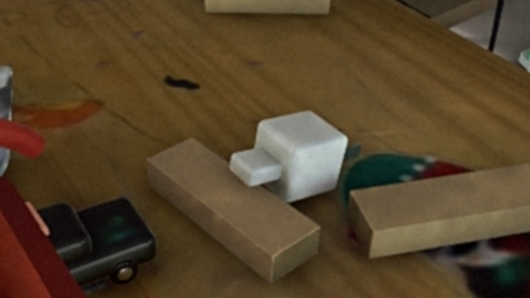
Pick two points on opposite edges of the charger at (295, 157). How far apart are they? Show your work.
Physical size ≈ 4.0 cm
Edges: (257, 128), (333, 187)
Size in pixels = √((333 − 257)² + (187 − 128)²) = 96 px
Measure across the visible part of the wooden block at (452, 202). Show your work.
Physical size ≈ 2.7 cm
Edges: (449, 176), (459, 243)
Size in pixels = √((459 − 449)² + (243 − 176)²) = 68 px
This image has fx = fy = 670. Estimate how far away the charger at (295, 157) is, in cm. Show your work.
Depth = focal length × physical size ÷ size in pixels = 670 × 4.0 ÷ 96 = 27.9 cm
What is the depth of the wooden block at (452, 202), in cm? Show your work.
Depth = focal length × physical size ÷ size in pixels = 670 × 2.7 ÷ 68 = 26.6 cm
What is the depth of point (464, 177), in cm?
25.9
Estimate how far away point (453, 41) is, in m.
0.374
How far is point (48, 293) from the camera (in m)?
0.107
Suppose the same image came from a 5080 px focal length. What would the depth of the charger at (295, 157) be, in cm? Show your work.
Depth = focal length × physical size ÷ size in pixels = 5080 × 4.0 ÷ 96 = 211.7 cm
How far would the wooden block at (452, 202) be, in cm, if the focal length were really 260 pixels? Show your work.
Depth = focal length × physical size ÷ size in pixels = 260 × 2.7 ÷ 68 = 10.3 cm
